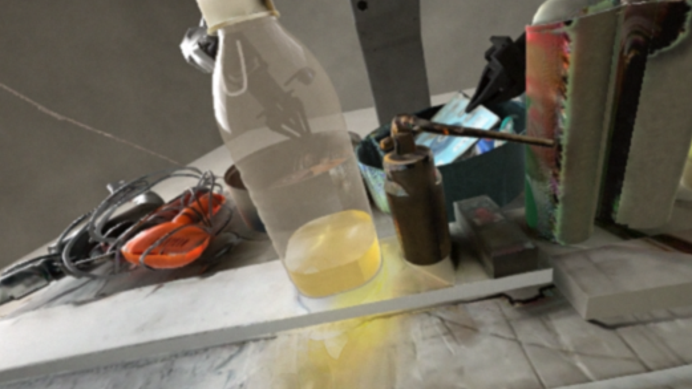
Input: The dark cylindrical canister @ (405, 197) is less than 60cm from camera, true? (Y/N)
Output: Y.
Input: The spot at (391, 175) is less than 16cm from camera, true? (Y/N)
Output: N.
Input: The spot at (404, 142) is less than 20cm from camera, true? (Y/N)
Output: N.
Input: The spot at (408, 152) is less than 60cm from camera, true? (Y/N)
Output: Y.
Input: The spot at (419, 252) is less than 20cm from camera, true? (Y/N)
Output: N.
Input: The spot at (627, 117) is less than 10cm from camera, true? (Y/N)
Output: N.
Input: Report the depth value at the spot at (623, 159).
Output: Approx. 25.8cm.
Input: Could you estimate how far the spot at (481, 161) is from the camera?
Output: Approx. 35.9cm.
